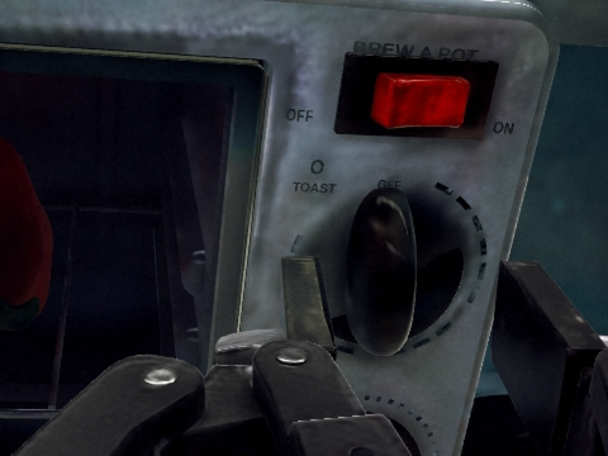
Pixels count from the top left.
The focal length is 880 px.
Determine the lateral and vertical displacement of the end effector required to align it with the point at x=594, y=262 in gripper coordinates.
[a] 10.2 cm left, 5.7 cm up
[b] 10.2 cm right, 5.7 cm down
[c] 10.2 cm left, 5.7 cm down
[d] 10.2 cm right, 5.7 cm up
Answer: b
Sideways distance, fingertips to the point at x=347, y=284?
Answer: 0.9 cm left.
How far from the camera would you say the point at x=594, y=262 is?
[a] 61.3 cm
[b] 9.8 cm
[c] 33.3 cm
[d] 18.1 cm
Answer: c
